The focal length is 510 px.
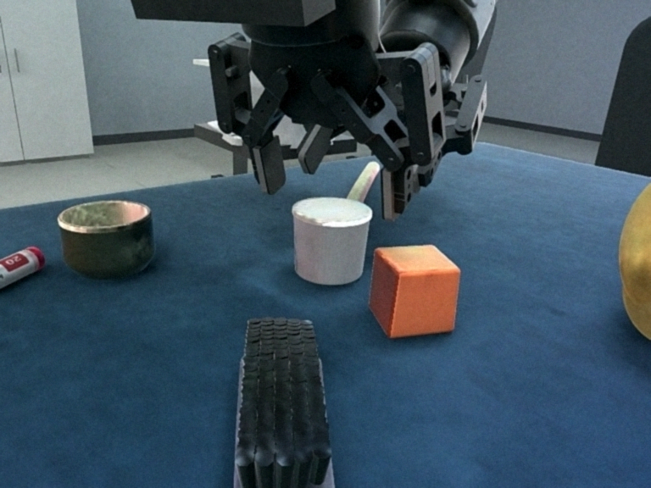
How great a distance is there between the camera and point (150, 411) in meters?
0.23

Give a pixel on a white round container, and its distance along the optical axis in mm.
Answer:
[316, 262], 343 mm

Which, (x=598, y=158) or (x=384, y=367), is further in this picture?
(x=598, y=158)

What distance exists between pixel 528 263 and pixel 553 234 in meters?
0.09

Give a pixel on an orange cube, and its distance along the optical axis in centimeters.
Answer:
[420,305], 28.6 centimeters

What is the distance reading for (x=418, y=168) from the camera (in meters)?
0.35

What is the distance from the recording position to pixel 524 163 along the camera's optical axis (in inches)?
29.80

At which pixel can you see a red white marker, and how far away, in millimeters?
(30, 257), 336 millimeters

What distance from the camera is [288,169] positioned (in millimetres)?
651

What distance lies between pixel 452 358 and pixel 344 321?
2.61 inches

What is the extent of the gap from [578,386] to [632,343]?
2.67 inches

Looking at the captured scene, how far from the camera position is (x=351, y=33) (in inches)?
9.98

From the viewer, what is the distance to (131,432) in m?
0.21

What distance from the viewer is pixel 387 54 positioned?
27.0 centimetres

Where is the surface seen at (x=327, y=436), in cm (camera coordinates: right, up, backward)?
(0.1, -6.8, -18.2)

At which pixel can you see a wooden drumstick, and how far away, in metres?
(370, 169), 0.600 metres

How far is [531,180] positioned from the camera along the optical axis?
657 mm

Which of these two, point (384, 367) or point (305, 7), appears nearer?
point (305, 7)

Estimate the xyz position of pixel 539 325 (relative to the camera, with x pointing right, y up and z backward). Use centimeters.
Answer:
(13.1, -5.0, -31.4)

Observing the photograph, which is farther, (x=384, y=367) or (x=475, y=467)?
(x=384, y=367)

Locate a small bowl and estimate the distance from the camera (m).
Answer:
(89, 247), 0.325 m

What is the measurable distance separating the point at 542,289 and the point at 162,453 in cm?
27.4
